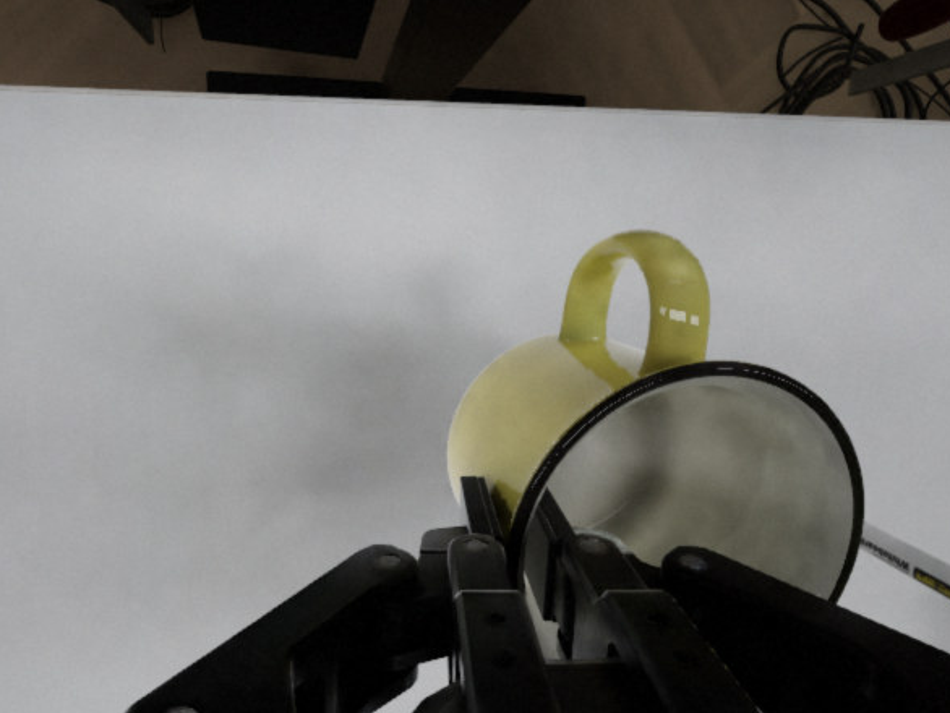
Q: Looking at this wrist-camera photo, should the end effector go up or down to be pointed right at the white marker at column 944, row 574?
A: down
Q: I need to line up with the white marker at column 944, row 574. How far sideways, in centimetres?
A: 21.9 right
Q: How far is the white marker at column 944, row 574 in front of your fingers, counting only the direction they point, in centimetres?
A: 8.0
